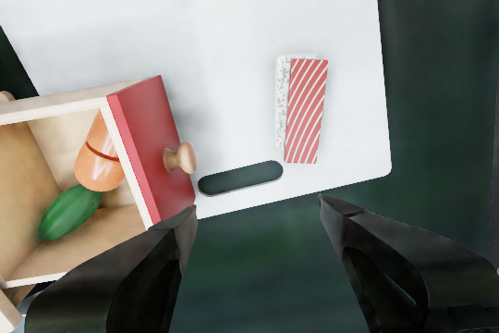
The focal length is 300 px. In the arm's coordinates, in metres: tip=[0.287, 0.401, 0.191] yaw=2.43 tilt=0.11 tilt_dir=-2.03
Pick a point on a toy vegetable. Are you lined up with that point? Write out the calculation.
Toy vegetable: pixel (91, 170)
Spot straight below the gripper: (256, 133)
Error right in the picture ≈ -0.125 m
Error up in the picture ≈ -0.009 m
Picture right, in the arm's axes = (cos(yaw), sin(yaw)) = (cos(2.43), sin(2.43)) = (-0.757, 0.653)
Picture up, in the arm's axes = (-sin(yaw), cos(yaw)) = (-0.653, -0.757)
Move = error right × picture right + error up × picture up = -0.125 × (-0.757, 0.653) + (-0.009) × (-0.653, -0.757) = (0.101, -0.075) m
Target = tip + move = (0.287, 0.401) + (0.101, -0.075) = (0.388, 0.326) m
Distance to move = √(0.101² + (-0.075)²) = 0.126 m
Lined up (within 0.02 m)? 0.126 ≥ 0.02, so no
